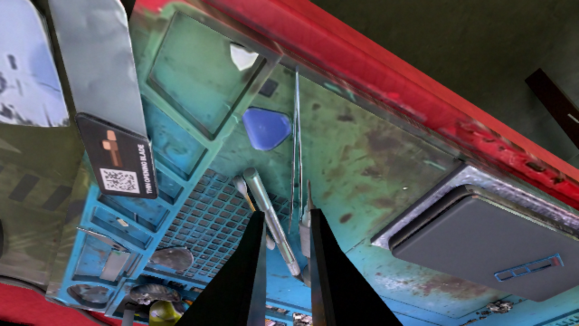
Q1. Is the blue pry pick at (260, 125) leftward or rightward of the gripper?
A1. left

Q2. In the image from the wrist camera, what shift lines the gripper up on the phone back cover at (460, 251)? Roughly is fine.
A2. 11 centimetres to the right, 6 centimetres down

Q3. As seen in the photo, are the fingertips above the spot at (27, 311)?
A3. yes

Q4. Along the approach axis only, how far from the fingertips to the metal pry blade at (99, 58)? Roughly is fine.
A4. 2 centimetres

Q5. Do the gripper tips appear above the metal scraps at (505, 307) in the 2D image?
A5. yes

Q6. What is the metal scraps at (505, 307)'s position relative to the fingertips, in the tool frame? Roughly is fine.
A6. 19 centimetres to the right, 16 centimetres down, 11 centimetres forward

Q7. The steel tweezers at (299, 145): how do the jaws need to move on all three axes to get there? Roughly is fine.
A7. 1 centimetre to the right, 3 centimetres up, 4 centimetres forward

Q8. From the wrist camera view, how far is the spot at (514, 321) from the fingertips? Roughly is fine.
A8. 33 centimetres

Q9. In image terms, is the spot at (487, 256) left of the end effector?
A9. no

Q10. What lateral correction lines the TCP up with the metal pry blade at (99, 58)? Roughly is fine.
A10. 8 centimetres to the left

